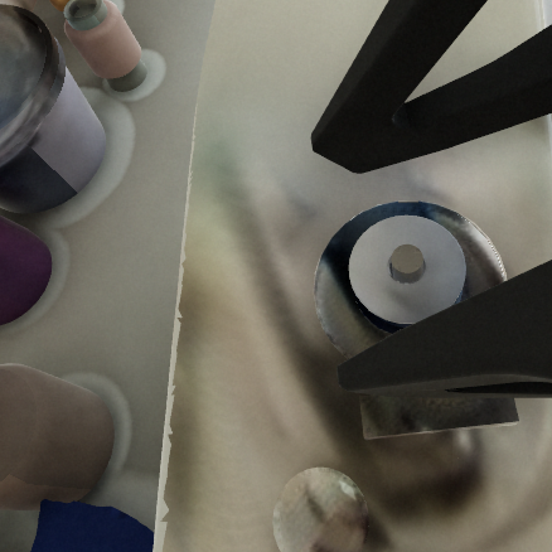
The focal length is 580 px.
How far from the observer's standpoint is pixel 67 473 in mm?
308

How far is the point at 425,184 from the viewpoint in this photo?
0.400ft

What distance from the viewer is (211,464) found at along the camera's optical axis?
117mm

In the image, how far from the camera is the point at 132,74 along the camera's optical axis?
439mm

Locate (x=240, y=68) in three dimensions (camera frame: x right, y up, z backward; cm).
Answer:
(-1.0, 5.9, -16.1)

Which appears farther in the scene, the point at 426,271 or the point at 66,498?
the point at 66,498

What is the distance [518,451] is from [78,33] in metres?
0.393

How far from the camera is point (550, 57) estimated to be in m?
0.092

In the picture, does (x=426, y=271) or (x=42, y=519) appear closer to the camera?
(x=426, y=271)

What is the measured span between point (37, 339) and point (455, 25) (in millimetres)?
359

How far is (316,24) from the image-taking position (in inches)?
5.92

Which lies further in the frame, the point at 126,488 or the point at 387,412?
the point at 126,488

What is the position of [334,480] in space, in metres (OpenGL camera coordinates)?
(0.010, -0.035, -0.103)

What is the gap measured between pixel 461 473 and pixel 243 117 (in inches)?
3.90

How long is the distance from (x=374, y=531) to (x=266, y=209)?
0.069 meters

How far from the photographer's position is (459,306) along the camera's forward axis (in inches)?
2.47

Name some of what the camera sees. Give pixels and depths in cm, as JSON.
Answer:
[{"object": "beige-brown thread spool", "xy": [32, 416], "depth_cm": 28.6}, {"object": "pink thread spool", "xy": [93, 23], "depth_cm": 39.0}]

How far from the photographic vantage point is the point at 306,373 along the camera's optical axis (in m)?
0.114
